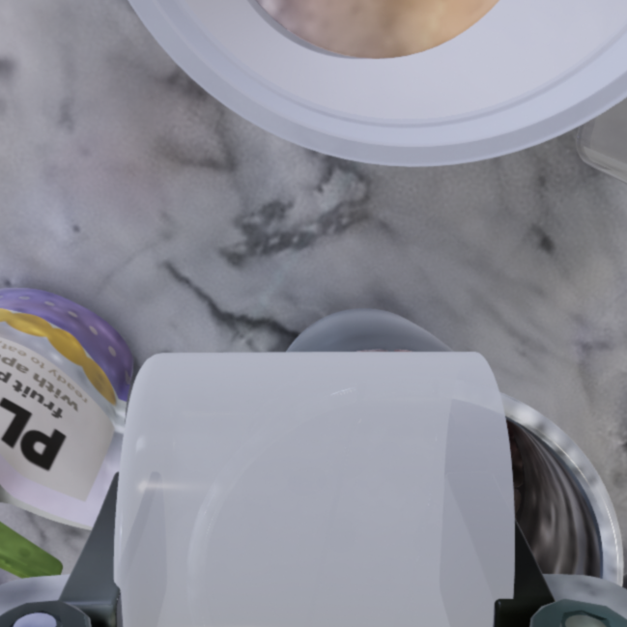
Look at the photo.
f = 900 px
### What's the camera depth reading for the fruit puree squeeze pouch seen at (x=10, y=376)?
9 inches.

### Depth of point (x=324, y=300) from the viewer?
Around 12 inches.

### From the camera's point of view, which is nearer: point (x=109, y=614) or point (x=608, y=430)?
Point (x=109, y=614), I think.

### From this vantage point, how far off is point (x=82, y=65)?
Point (x=82, y=65) sits about 11 inches away.

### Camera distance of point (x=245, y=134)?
Roughly 11 inches.

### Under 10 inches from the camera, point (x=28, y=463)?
Yes.

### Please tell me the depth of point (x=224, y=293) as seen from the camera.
It's roughly 12 inches from the lens.

